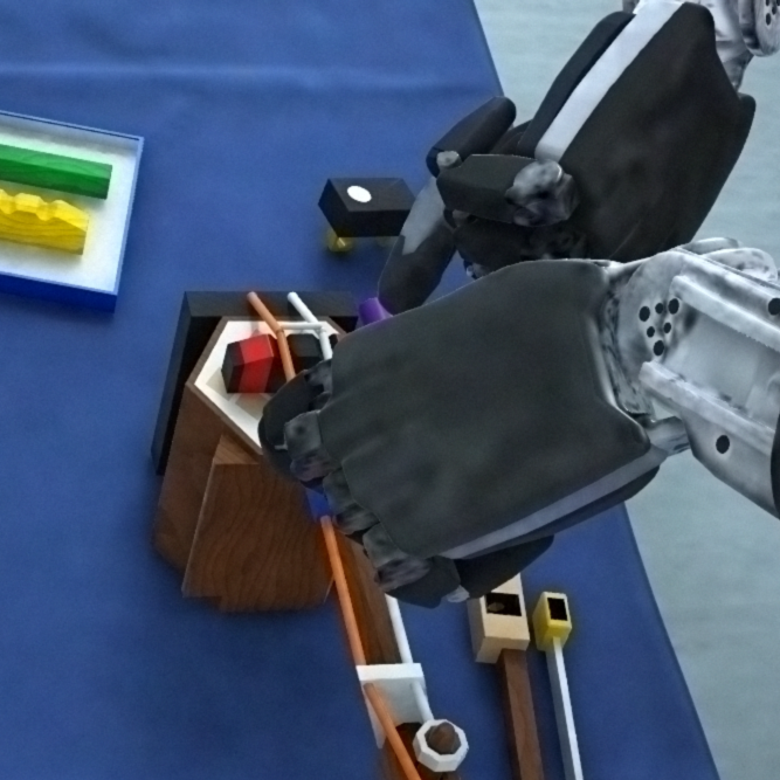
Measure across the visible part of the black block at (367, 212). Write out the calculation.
True span: about 2.8 cm
Edge pixels: (367, 177), (367, 237)
Span in pixels = 237 - 177 = 60 px
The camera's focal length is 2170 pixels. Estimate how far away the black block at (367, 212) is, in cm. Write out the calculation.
Distance from the camera = focal length * true span / span in pixels = 2170 * 2.8 / 60 = 101.3 cm
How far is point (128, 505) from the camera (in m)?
0.859
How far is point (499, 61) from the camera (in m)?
2.391
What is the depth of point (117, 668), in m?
0.802
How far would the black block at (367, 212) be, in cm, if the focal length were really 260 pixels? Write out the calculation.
Distance from the camera = focal length * true span / span in pixels = 260 * 2.8 / 60 = 12.1 cm
